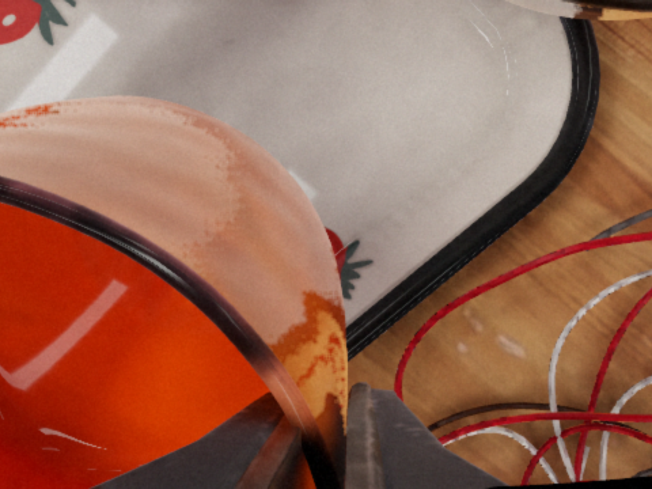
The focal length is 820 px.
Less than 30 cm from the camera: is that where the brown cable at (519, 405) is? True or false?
True

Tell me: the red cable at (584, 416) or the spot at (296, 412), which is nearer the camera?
It looks like the spot at (296, 412) is nearer.

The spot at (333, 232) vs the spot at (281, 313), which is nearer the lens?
The spot at (281, 313) is the nearer one.

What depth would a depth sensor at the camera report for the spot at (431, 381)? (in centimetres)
The depth is 23.1 cm.

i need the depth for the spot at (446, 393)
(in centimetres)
About 23.0 cm from the camera.

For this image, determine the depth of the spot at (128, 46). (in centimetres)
Depth: 24.6 cm.

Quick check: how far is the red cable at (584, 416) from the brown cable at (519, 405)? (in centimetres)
approx 2.4 cm

